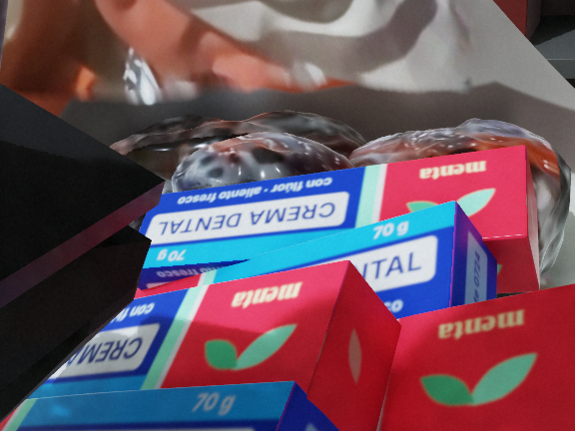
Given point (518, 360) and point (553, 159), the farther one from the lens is point (553, 159).
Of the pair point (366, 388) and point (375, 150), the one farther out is point (375, 150).
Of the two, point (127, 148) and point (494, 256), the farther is point (127, 148).
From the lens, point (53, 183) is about 11.8 cm away.
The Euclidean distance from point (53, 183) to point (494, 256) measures 13.3 cm.
